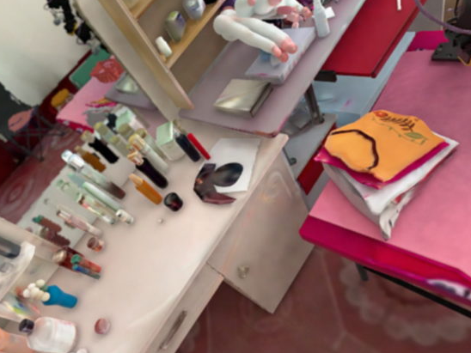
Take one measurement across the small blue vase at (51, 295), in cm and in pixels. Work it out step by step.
True span ~ 14.6 cm
Edges: (28, 285), (74, 306)
Apparent span = sqrt((74 - 28)**2 + (306 - 285)**2) = 51 px
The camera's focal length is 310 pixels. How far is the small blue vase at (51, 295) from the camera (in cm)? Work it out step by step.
Depth = focal length * true span / apparent span = 310 * 14.6 / 51 = 88.7 cm
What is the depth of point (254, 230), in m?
1.008
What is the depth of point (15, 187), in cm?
90.0
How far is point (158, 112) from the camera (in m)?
1.141
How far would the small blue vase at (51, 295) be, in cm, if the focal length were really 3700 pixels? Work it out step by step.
Depth = focal length * true span / apparent span = 3700 * 14.6 / 51 = 1059.2 cm
